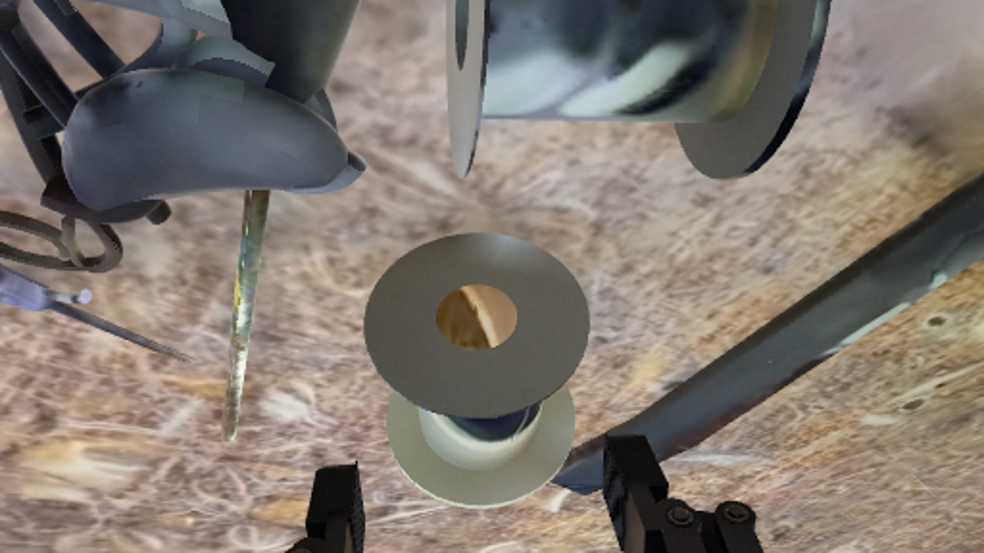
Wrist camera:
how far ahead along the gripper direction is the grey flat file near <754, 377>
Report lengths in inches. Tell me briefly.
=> The grey flat file: 3.0 inches.
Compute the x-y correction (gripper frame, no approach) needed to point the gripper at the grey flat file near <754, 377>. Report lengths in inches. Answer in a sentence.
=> To center the grey flat file near <754, 377> on the tool axis, the gripper moves 3.8 inches to the right and 1.2 inches down.
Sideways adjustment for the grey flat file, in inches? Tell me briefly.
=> For the grey flat file: 3.8 inches to the right.
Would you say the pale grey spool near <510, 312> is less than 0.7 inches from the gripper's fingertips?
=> no
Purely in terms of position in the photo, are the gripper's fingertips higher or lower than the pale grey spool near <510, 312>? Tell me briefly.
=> The gripper's fingertips are lower in the photo.
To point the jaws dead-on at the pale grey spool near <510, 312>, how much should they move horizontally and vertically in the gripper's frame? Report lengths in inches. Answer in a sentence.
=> To line the gripper up with the pale grey spool near <510, 312> in its own frame, it should move 0.4 inches to the right and 0.9 inches up.
